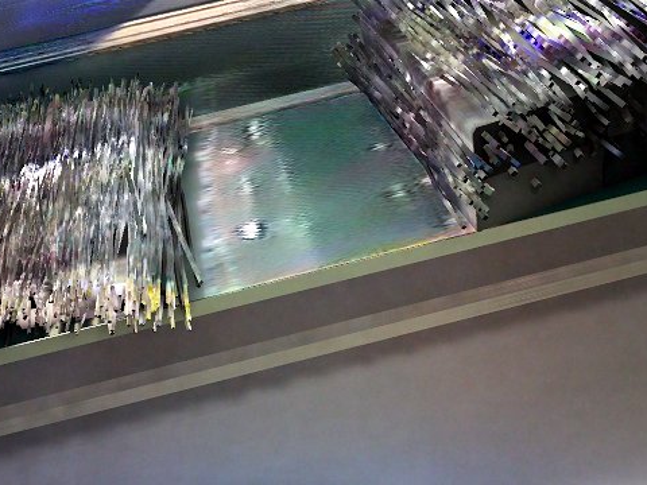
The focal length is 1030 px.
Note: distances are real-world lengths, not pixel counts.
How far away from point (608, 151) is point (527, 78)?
0.179m

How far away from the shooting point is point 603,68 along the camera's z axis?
1.348 metres

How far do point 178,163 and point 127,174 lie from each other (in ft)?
0.338

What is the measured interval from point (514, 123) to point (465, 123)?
62 millimetres

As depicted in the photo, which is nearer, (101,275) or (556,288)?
(101,275)

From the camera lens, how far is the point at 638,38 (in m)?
1.382

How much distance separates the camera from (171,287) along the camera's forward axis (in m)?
1.374

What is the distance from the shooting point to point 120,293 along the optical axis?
137.8cm

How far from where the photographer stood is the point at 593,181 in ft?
4.793

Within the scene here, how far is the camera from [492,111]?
1.326m

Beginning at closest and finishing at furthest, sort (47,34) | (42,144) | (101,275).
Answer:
(101,275) → (42,144) → (47,34)

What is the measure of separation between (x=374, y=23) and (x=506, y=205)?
1.214 feet

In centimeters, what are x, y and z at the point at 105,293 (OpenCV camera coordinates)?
(-28.7, 6.7, 134.9)

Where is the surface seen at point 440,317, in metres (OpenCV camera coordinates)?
(0.242, 0.156, 2.136)

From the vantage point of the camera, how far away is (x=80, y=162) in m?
1.593

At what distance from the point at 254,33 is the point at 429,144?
66.1 centimetres

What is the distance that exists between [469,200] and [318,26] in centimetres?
71.0

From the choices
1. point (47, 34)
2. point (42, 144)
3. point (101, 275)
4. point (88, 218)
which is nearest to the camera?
point (101, 275)

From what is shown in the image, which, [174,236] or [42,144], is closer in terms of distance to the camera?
[174,236]

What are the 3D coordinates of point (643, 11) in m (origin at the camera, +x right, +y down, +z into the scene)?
(0.466, -0.336, 1.500)

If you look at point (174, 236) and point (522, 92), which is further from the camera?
point (174, 236)

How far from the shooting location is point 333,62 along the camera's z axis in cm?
185.1

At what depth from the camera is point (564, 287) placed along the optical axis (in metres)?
2.164
